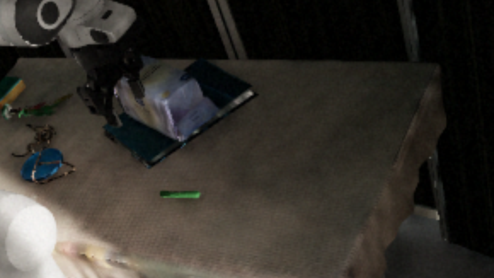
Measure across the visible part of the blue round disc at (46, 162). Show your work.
True size: about 10.5 cm
Edge pixels: (22, 175), (62, 155)
Apparent size = sqrt((62 - 22)^2 + (175 - 155)^2) = 45 px
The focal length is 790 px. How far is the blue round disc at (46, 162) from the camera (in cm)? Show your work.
Depth = focal length * true size / apparent size = 790 * 10.5 / 45 = 184.3 cm
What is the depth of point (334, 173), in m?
1.461
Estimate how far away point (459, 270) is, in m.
2.117
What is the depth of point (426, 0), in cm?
165.5
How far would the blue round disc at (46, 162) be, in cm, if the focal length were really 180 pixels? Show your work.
Depth = focal length * true size / apparent size = 180 * 10.5 / 45 = 42.0 cm
